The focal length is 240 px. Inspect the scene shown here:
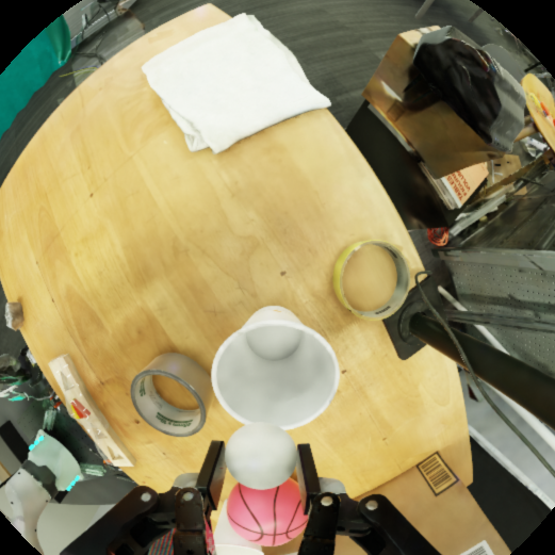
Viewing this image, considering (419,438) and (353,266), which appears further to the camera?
(419,438)

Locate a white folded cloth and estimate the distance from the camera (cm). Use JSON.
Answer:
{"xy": [224, 72], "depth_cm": 20.9}

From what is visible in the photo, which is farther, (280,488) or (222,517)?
(222,517)

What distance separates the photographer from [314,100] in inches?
8.81

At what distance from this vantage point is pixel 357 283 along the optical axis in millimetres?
256

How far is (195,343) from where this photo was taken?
0.258 meters

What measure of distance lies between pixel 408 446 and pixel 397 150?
845 mm

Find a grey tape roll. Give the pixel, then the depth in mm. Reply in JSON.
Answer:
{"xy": [141, 400], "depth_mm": 223}

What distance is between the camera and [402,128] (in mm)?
526

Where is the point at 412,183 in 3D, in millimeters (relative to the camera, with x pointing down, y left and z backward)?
(-339, -477, -725)

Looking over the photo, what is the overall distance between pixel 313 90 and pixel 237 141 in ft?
0.362

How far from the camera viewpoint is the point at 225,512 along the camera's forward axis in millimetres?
251

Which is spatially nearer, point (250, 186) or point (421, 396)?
point (250, 186)

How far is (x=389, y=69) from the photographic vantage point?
0.386m

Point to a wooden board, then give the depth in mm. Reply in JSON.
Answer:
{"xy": [111, 447], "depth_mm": 257}

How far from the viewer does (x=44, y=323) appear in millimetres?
250

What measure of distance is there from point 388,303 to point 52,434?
86.4cm

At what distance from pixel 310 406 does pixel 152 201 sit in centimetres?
26.0

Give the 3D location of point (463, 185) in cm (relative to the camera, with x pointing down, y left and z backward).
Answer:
(-30.3, -59.2, -57.6)

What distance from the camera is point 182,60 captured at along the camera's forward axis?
8.15 inches

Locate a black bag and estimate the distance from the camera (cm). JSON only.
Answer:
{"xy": [451, 85], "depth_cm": 23.6}

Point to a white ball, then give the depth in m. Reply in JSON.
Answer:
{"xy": [258, 461], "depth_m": 0.089}
